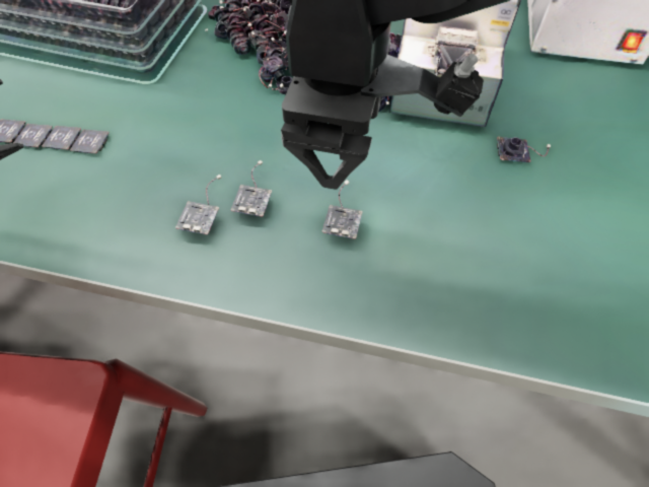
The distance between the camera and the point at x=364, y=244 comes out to 548 millimeters.
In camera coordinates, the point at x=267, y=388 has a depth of 1211 millimeters.
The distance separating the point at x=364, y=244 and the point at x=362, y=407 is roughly 751 millimeters.
